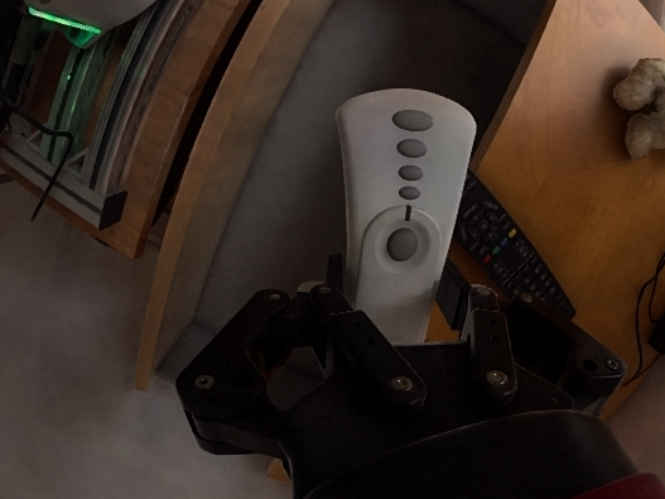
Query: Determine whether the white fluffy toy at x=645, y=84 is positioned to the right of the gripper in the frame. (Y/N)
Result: Y
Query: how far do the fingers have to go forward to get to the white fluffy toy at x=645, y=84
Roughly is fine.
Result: 7 cm
